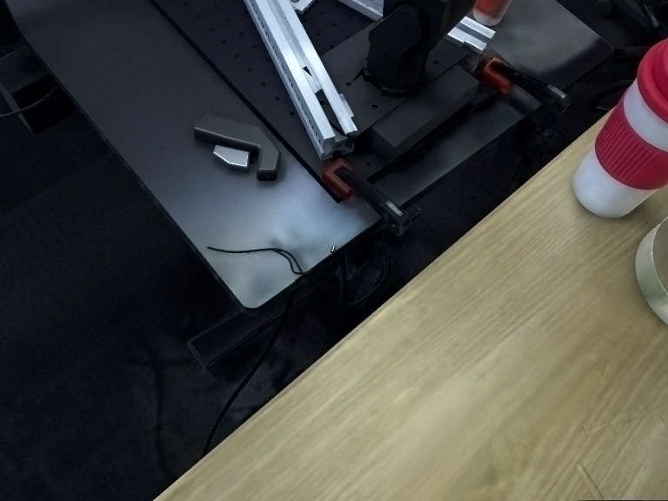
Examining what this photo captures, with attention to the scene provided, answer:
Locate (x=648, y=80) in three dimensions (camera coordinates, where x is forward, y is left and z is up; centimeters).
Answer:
(47.7, -25.0, 13.5)

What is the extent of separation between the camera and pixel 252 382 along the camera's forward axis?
126.1cm

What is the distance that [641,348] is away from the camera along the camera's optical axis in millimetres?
547

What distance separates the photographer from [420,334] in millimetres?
535

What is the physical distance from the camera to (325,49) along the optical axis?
712 millimetres

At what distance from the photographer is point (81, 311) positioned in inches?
51.13

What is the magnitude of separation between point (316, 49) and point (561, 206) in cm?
33.4

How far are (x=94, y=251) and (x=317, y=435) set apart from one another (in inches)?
40.86

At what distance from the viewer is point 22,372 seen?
1229 mm

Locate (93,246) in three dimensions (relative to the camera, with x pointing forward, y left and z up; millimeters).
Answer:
(1371, 550, 9)

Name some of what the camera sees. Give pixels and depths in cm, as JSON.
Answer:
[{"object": "dark grey angular block", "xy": [243, 141], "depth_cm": 63.0}]

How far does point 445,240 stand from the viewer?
4.788 feet

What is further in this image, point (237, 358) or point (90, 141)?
point (90, 141)

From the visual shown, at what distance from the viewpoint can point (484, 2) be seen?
2.453ft

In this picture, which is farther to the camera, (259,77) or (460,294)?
(259,77)

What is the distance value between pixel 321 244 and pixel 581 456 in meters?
0.30

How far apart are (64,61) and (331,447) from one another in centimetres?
51.7

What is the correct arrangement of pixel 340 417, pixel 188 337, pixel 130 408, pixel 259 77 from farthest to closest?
pixel 188 337
pixel 130 408
pixel 259 77
pixel 340 417
